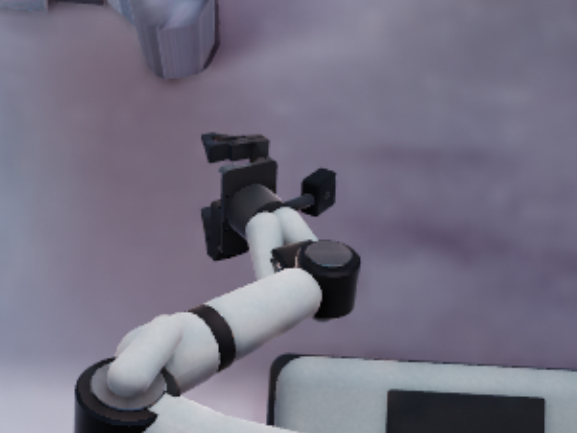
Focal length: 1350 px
Determine whether the spot at pixel [81, 428] is positioned at a distance of less than 0.5 m from the camera. Format: JSON -> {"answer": false}
Camera-to-spot at pixel [148, 372] range? [m] Format: JSON -> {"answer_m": 1.121}
How far off is the spot at pixel [144, 422] from whoever took this picture? [m] Format: JSON -> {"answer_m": 1.100}
In this picture, how far from the camera is the spot at pixel [87, 409]? [m] Format: JSON -> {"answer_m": 1.105}
Report the depth value at the spot at pixel [353, 278]. [m] Format: JSON -> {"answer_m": 1.320}
Camera distance of the spot at pixel [221, 236]? [m] Format: JSON -> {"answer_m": 1.457}
Can you tell how far the spot at pixel [179, 2] is from the camera? [m] Format: JSON -> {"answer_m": 1.654}
